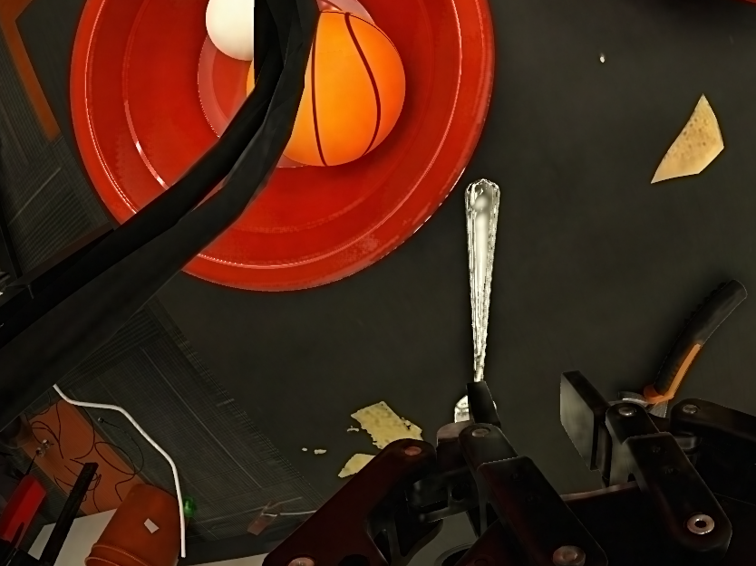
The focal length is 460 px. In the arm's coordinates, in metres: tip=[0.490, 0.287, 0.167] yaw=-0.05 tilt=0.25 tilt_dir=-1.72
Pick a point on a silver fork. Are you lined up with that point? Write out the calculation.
Silver fork: at (482, 256)
Where the gripper would land: (493, 300)
Gap right in the image: about -0.005 m
Gap up in the image: about 0.026 m
Image right, in the arm's axes = (cos(yaw), sin(yaw)) = (cos(-0.05), sin(-0.05)) = (0.999, -0.050)
Image up, in the arm's axes = (-sin(yaw), cos(yaw)) = (0.050, 0.999)
Move = gap right * image right + gap up * image up = -0.005 * (0.999, -0.050) + 0.026 * (0.050, 0.999) = (-0.004, 0.026) m
Goal = tip + move = (0.490, 0.287) + (-0.004, 0.026) = (0.486, 0.313) m
Length of the move = sqrt((-0.004)^2 + 0.026^2) = 0.026 m
Lined up (within 0.02 m)? 0.026 >= 0.02, so no
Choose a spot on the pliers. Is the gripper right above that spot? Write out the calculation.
Pliers: at (694, 342)
Where the gripper would land: (493, 300)
Gap right in the image: about 0.118 m
Gap up in the image: about -0.032 m
Image right, in the arm's axes = (cos(yaw), sin(yaw)) = (cos(-0.05), sin(-0.05)) = (0.999, -0.050)
Image up, in the arm's axes = (-sin(yaw), cos(yaw)) = (0.050, 0.999)
Move = gap right * image right + gap up * image up = 0.118 * (0.999, -0.050) + (-0.032) * (0.050, 0.999) = (0.116, -0.038) m
Goal = tip + move = (0.490, 0.287) + (0.116, -0.038) = (0.606, 0.249) m
Length of the move = sqrt(0.116^2 + (-0.038)^2) = 0.122 m
Lined up (within 0.02 m)? 0.122 >= 0.02, so no
